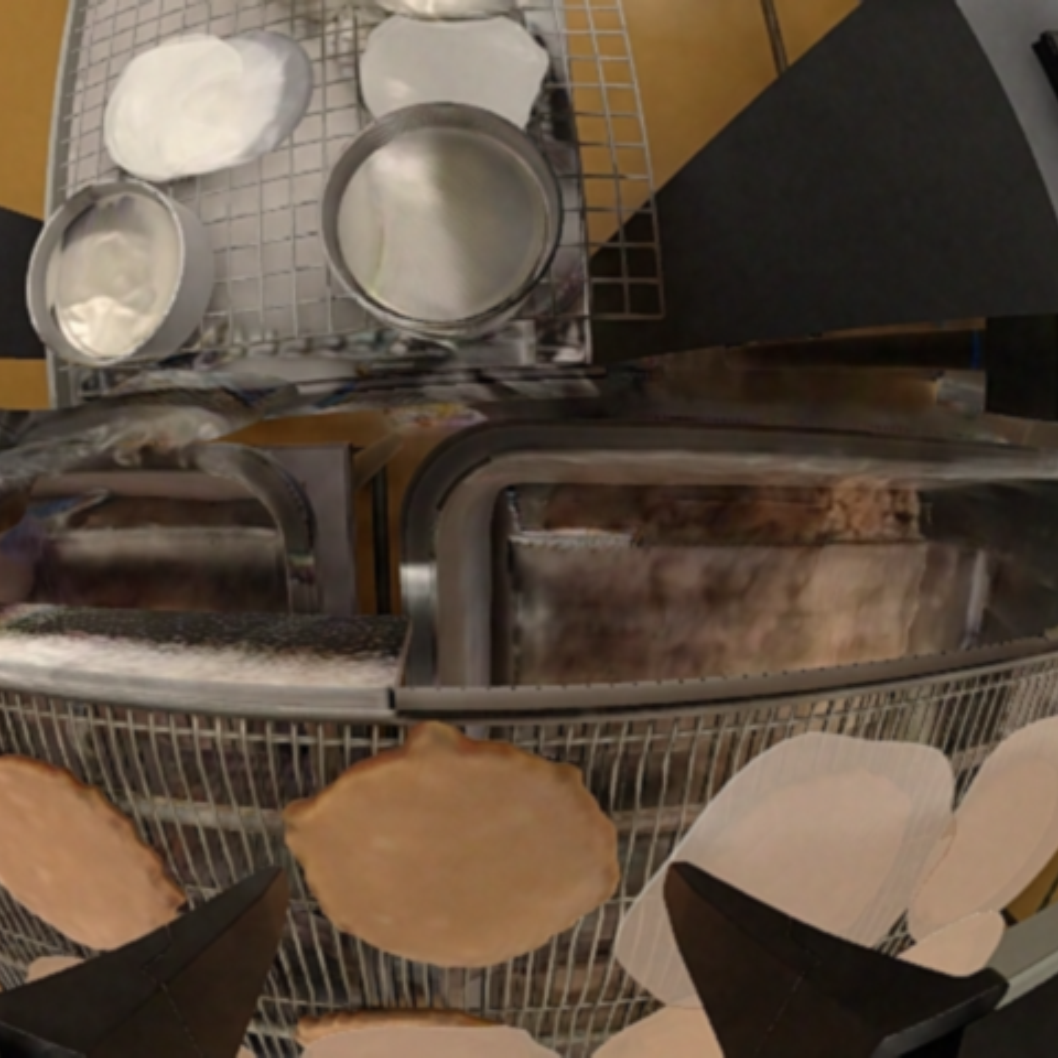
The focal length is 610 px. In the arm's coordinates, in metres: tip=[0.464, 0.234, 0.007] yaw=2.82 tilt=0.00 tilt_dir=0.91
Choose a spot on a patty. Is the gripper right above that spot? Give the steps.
Patty: at (512, 832)
Going straight down, the gripper lands at: (475, 802)
Gap right in the picture ≈ 0.010 m
Gap up in the picture ≈ -0.010 m
Picture right, in the arm's axes = (cos(yaw), sin(yaw)) = (cos(2.82), sin(2.82)) = (-0.949, 0.316)
Picture up, in the arm's axes = (-sin(yaw), cos(yaw)) = (-0.316, -0.949)
Move = gap right · picture right + gap up · picture up = 0.010 · (-0.949, 0.316) + (-0.010) · (-0.316, -0.949) = (-0.006, 0.013) m
Goal = tip + move = (0.464, 0.234) + (-0.006, 0.013) = (0.458, 0.247) m
Distance to move = √((-0.006)² + 0.013²) = 0.014 m
Lined up (within 0.02 m)? 0.014 < 0.02, so yes
